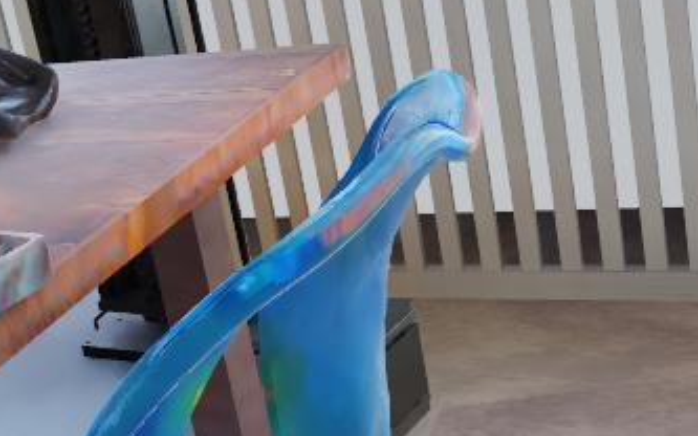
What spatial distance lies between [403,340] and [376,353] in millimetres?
874

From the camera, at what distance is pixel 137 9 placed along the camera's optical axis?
1581 mm

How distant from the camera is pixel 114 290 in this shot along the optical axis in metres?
1.751

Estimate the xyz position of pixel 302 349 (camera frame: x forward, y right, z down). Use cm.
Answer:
(75.9, -2.3, 6.6)

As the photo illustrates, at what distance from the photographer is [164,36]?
1.671 m

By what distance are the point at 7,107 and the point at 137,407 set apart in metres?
0.483

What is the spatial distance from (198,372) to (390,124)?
29.3 centimetres

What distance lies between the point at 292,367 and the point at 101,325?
3.621 ft

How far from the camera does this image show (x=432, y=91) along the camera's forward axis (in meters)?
0.928

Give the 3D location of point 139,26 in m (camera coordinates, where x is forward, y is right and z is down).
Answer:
(1.585, -0.220, -0.202)

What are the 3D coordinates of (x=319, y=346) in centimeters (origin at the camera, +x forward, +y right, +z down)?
(77.1, -1.5, 6.6)

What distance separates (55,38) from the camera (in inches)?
64.92

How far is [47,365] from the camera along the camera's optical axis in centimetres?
174.1

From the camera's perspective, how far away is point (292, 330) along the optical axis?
2.432 ft

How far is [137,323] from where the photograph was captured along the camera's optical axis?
1774 millimetres

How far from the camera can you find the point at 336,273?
75.7cm
